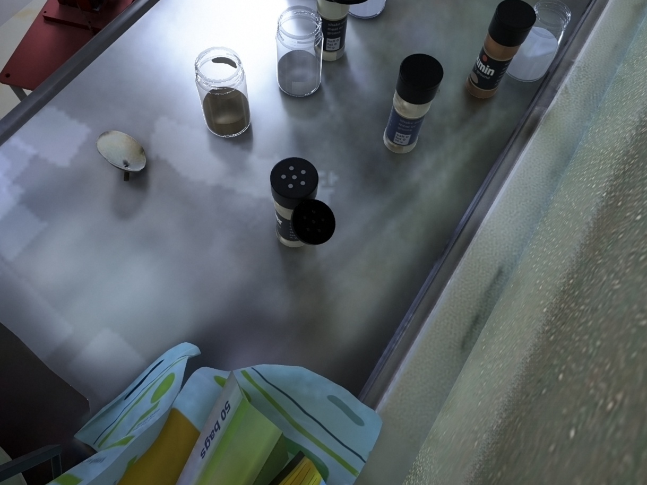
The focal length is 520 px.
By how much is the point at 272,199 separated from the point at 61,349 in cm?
24.8

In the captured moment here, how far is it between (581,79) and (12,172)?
2.035 feet

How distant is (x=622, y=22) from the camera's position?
61.1 centimetres

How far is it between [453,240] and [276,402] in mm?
256

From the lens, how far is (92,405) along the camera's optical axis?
1.532 ft

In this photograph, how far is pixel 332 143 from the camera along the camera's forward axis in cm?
59.1

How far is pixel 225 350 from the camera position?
493 mm

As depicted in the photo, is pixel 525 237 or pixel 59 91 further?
pixel 59 91

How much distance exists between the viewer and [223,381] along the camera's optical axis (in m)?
0.374

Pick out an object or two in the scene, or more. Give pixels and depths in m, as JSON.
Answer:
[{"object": "clear glass jar", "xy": [305, 63], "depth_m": 0.562}, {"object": "tall brown spice jar", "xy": [490, 60], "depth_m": 0.573}]

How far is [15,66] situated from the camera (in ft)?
3.944

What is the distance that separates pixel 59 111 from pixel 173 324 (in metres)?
0.288

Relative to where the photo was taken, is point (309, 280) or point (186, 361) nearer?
point (186, 361)

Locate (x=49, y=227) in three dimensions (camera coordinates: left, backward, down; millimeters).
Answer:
(278, -533, -15)

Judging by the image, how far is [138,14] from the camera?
651 millimetres

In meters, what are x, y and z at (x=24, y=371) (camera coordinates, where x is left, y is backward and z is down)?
(0.271, -0.475, 0.117)

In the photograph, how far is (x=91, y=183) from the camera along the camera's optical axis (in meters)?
0.555

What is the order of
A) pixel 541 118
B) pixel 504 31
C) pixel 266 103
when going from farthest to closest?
pixel 266 103 → pixel 541 118 → pixel 504 31
